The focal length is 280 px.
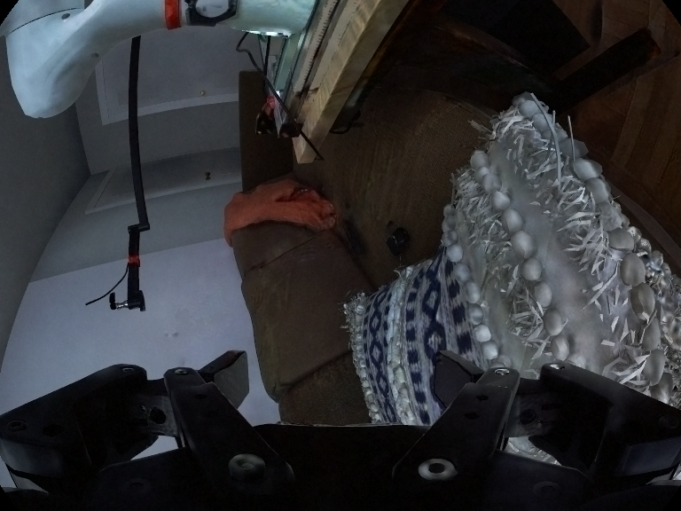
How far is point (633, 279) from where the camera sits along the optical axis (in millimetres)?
82

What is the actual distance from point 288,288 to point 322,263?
0.15m

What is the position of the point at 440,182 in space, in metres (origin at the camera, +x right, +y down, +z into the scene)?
(0.202, -0.148, 0.535)

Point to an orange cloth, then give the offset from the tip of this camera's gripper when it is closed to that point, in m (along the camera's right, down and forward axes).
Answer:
(289, 198), offset (-0.219, -0.299, 1.055)

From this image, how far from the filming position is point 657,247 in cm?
23.2

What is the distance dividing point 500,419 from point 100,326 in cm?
163.7

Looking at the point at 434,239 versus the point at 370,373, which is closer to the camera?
the point at 370,373

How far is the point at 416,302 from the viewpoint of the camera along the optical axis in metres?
0.28

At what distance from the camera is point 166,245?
5.156ft

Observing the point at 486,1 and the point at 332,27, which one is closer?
the point at 332,27

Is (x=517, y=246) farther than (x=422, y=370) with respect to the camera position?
No

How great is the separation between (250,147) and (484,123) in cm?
121.7

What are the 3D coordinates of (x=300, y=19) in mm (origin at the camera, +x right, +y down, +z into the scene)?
(-46, -270, 242)

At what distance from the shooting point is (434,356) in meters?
0.23

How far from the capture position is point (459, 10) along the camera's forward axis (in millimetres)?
560

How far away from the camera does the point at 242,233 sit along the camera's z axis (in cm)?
128.0

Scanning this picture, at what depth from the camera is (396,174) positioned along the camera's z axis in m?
0.65

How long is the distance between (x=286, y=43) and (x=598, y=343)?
481 mm
